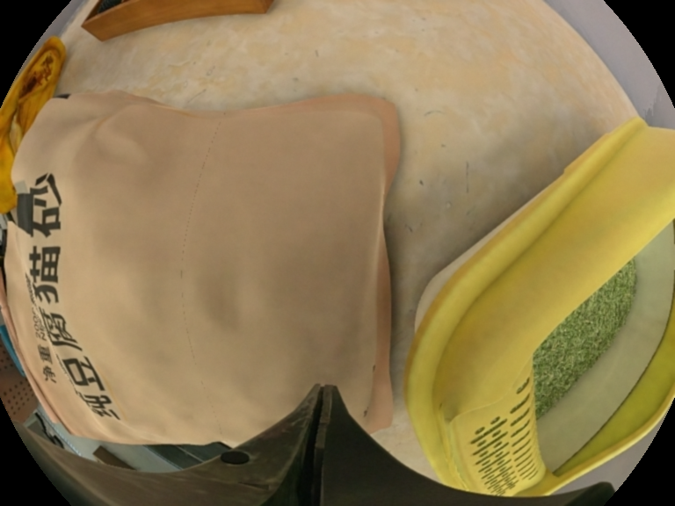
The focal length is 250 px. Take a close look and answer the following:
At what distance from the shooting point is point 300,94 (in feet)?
0.536

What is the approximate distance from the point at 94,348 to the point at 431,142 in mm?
246

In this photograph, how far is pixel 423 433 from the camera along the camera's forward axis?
0.098m

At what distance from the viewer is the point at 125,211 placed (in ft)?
0.245

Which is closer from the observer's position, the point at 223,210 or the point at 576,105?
the point at 223,210

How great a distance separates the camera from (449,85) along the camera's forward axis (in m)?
0.162

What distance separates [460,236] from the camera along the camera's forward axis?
175mm

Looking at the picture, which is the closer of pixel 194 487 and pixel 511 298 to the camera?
pixel 194 487

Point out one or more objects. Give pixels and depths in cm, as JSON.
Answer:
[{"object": "yellow litter box", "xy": [564, 426], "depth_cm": 14.8}, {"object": "green litter", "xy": [591, 357], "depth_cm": 17.5}]

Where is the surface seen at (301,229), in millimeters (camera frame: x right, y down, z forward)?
(-14, -9, 101)

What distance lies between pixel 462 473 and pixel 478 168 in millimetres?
212

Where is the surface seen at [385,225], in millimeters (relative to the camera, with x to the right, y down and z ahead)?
(33, -19, 174)

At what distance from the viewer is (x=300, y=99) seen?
164 mm

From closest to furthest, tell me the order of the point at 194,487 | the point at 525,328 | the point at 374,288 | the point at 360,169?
the point at 194,487, the point at 525,328, the point at 360,169, the point at 374,288

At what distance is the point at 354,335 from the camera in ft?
0.420

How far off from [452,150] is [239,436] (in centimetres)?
24.4

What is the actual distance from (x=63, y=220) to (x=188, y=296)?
0.247ft

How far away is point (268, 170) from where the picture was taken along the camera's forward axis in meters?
0.101
